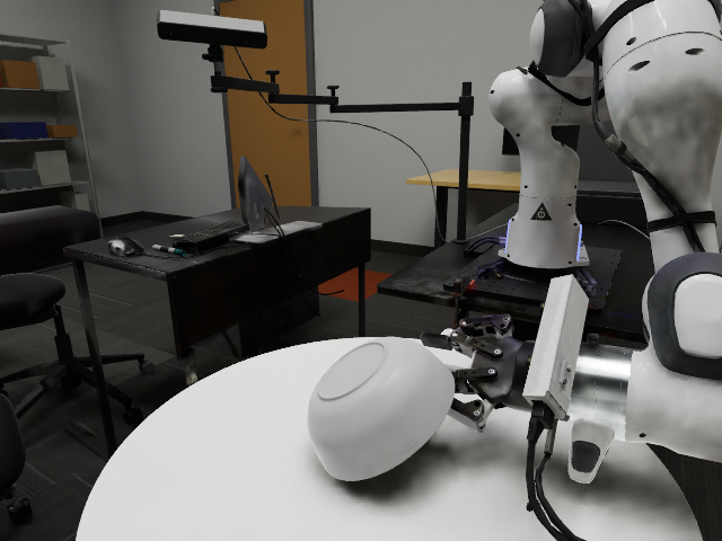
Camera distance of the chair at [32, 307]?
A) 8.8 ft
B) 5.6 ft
B
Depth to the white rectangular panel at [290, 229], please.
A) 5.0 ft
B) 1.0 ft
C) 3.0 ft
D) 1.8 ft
A
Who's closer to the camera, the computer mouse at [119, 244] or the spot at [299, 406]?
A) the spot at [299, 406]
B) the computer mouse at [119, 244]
A
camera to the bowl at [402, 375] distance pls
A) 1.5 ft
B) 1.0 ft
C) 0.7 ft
A
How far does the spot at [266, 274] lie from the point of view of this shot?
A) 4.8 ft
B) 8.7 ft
A
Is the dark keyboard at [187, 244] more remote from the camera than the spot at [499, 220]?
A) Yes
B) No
B
